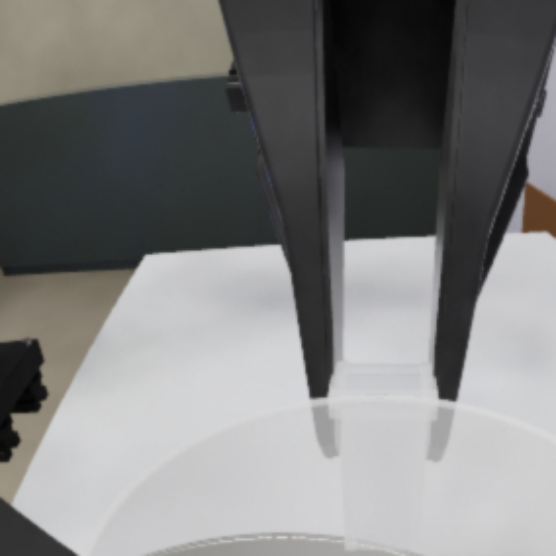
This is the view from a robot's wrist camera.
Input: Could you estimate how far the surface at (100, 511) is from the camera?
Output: 35.6cm
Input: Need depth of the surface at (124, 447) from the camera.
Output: 41.9cm
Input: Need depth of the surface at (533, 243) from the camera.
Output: 74.7cm
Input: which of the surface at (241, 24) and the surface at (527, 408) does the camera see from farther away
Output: the surface at (527, 408)
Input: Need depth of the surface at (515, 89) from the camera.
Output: 8.0cm
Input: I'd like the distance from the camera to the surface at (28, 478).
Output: 39.0cm
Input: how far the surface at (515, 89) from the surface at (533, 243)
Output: 73.6cm
